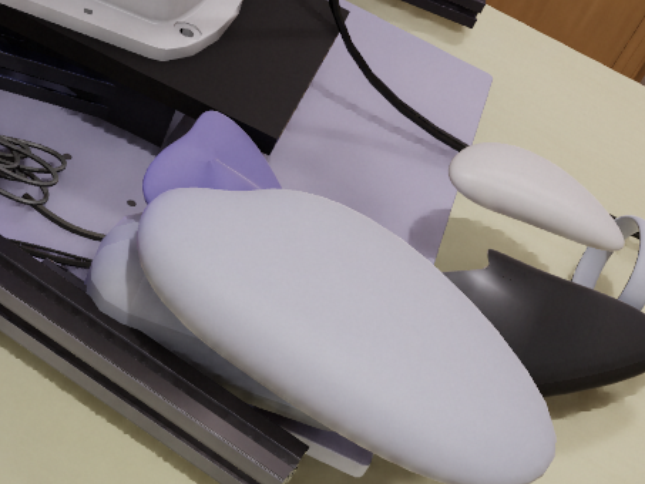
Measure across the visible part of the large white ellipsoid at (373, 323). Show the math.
True span ≈ 21.3 cm
Endpoints: (138, 213), (546, 404)
Span in the image = √((546 − 138)² + (404 − 213)²) = 450 px
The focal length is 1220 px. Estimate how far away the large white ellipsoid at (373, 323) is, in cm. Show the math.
Distance = focal length × true span ÷ span in the image = 1220 × 21.3 ÷ 450 = 57.7 cm
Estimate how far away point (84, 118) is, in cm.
71.4
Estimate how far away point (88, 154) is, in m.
0.693
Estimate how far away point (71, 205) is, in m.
0.657
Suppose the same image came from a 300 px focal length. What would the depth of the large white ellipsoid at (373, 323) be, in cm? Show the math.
Distance = focal length × true span ÷ span in the image = 300 × 21.3 ÷ 450 = 14.2 cm
